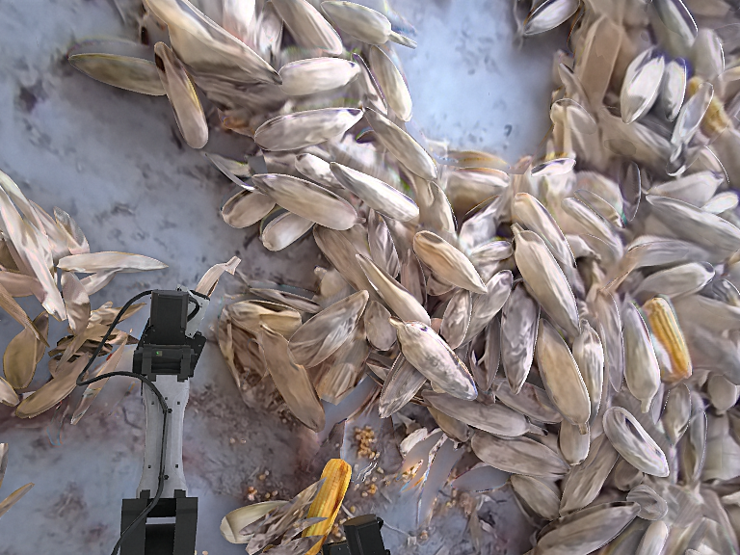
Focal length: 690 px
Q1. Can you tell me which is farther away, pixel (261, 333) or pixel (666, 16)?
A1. Pixel (666, 16) sits farther back.

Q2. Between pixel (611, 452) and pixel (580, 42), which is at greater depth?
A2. It's pixel (580, 42).

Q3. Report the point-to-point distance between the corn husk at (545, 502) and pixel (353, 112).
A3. Somewhere around 87 cm.

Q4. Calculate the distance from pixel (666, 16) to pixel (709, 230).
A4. About 53 cm apart.

